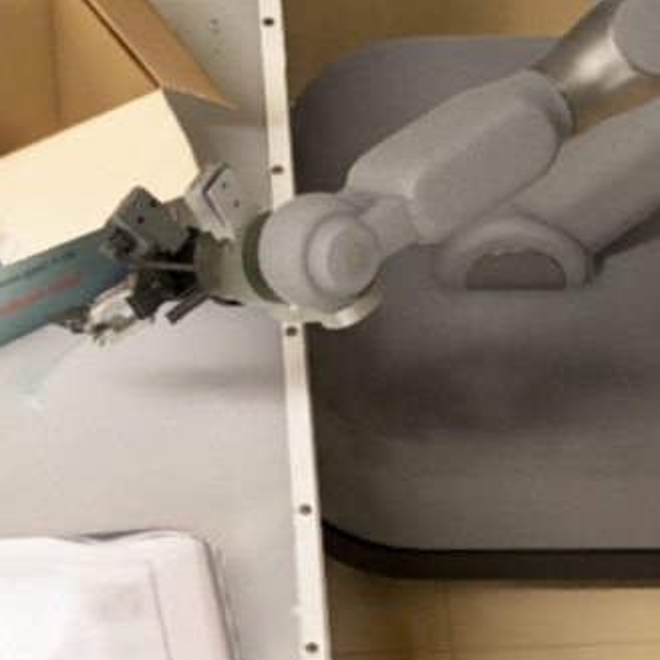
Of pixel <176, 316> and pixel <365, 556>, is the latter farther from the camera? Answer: yep
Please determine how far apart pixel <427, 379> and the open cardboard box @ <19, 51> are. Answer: Straight line: 0.57 m.
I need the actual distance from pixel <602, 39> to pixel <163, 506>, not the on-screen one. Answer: Best guess: 0.61 m.
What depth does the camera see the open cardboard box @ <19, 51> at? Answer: Roughly 4.51 m.
